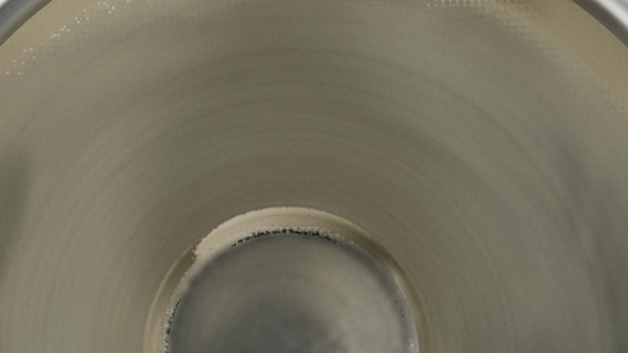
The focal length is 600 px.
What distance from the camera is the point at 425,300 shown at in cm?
10.7

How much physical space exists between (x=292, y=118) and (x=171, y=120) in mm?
20

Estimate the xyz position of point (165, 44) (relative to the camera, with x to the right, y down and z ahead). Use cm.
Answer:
(-1.6, -1.4, 6.5)

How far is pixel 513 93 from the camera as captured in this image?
0.07 m

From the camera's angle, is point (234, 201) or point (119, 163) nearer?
point (119, 163)

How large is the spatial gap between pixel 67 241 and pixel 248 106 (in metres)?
0.03

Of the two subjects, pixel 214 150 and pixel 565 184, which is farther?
pixel 214 150

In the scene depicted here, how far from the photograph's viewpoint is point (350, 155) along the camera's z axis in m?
0.10

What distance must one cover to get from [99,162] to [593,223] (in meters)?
0.06

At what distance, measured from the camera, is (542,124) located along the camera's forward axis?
6.6cm

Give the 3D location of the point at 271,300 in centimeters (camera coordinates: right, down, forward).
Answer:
(-0.8, 2.3, 10.8)

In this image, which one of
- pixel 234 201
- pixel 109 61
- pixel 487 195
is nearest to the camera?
pixel 109 61

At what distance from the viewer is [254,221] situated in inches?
4.43

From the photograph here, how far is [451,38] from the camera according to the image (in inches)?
2.59

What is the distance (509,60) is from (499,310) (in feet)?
0.14

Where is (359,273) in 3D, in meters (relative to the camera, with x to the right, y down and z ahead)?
(0.008, 0.018, 0.112)

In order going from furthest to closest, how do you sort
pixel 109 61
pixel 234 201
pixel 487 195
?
pixel 234 201 → pixel 487 195 → pixel 109 61

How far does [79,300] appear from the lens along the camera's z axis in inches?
3.26

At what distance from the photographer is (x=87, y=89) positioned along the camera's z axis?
0.201 ft

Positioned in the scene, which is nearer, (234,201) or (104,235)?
(104,235)

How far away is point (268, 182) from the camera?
4.24 inches

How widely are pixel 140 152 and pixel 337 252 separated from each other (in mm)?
47
